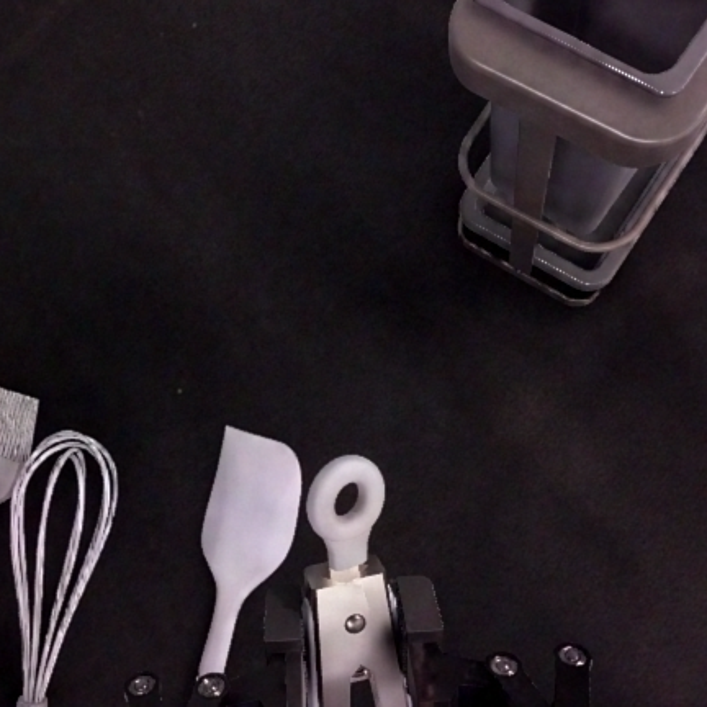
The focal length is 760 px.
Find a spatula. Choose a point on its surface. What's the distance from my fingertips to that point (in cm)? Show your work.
Where the fingertips would meet: at (350, 616), depth: about 17.8 cm
Spatula: at (241, 531), depth: about 32.7 cm
Ahead = object depth - fingertip depth = 32.7 - 17.8 = 14.9 cm
Right of the fingertips: about -3.8 cm
Down from the fingertips: about 1.5 cm
Straight-line distance = sqrt(ahead^2 + right^2 + down^2) = sqrt(14.9^2 + (-3.8)^2 + 1.5^2) = 15.4 cm
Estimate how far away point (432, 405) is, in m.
0.320
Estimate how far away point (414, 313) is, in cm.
32.7
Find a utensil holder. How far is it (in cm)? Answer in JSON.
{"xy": [475, 41], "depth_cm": 16.9}
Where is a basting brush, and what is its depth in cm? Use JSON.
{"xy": [0, 423], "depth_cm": 35.6}
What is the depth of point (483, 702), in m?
0.151
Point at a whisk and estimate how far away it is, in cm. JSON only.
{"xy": [30, 675], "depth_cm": 32.4}
